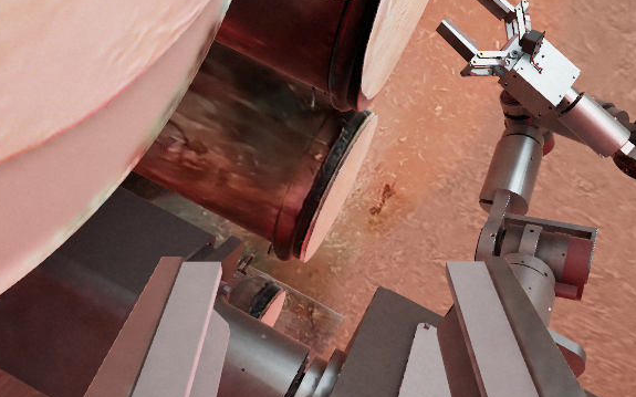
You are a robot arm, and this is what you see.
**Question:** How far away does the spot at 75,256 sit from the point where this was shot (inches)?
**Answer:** 18.5 in

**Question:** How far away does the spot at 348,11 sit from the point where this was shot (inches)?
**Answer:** 30.4 in

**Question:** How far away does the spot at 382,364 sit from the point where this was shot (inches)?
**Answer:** 19.4 in

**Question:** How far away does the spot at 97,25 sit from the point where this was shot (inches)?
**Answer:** 8.6 in

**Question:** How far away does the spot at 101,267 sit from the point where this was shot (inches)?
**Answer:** 18.5 in

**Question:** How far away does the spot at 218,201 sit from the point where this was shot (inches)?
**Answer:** 48.5 in

